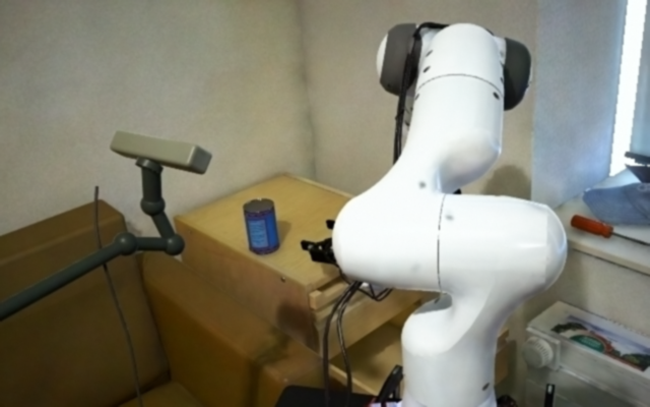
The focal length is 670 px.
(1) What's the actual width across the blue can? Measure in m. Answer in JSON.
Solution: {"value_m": 0.07}
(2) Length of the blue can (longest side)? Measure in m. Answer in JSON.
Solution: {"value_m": 0.13}
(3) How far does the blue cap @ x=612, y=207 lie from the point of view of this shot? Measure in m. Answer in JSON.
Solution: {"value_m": 1.50}
